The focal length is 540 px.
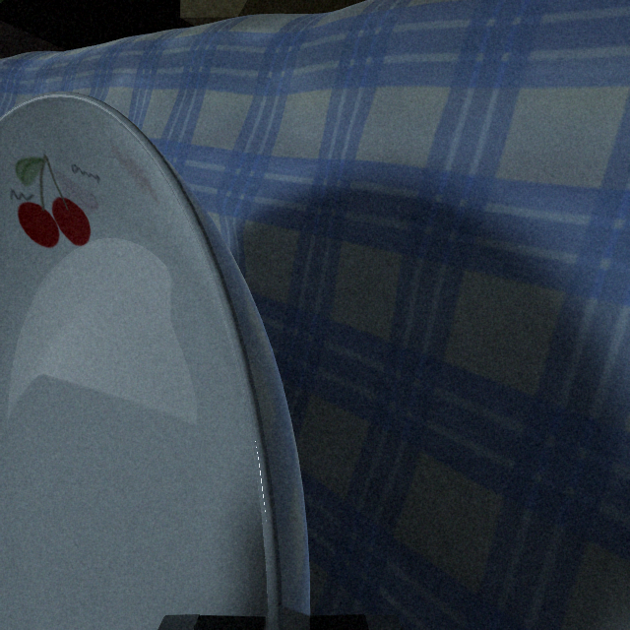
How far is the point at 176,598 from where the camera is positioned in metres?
0.116

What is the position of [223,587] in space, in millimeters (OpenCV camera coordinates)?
(-18, 53, 105)

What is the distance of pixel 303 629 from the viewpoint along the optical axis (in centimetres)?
6.8

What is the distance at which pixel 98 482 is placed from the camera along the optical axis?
14.2cm

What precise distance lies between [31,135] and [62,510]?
3.99 inches

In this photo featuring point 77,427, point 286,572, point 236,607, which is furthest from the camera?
point 77,427

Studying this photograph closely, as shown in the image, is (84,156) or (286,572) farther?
(84,156)

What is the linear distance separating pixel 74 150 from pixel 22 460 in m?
0.104

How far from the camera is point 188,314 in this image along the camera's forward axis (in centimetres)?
11.8

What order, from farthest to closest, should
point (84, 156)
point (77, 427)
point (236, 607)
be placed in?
point (77, 427)
point (84, 156)
point (236, 607)

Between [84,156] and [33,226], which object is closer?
[84,156]

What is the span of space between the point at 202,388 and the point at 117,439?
0.124ft

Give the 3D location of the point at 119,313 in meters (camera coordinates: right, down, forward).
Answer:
(-0.051, 0.000, 0.141)

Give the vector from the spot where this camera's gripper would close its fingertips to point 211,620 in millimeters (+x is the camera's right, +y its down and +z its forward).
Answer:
(-10, -9, -6)

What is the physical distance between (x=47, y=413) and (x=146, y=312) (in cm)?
6.0

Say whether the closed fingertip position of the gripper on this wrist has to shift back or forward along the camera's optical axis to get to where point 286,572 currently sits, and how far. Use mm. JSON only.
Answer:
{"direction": "back", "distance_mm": 20}

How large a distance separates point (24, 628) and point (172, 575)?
0.080 meters

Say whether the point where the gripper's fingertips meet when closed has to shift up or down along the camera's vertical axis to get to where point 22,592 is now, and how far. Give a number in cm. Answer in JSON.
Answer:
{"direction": "down", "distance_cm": 3.2}

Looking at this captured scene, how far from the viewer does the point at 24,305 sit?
0.173 metres

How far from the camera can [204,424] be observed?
11.4 cm

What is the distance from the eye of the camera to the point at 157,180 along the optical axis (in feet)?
0.325

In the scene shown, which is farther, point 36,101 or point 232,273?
point 36,101

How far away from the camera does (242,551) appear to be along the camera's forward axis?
10.1 centimetres

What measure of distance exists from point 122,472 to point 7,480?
71 mm

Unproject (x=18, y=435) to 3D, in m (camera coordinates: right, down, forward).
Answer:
(-0.097, 0.039, 0.177)

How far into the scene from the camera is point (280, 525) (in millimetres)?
63

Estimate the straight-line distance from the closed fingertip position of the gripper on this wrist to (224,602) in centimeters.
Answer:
2.5
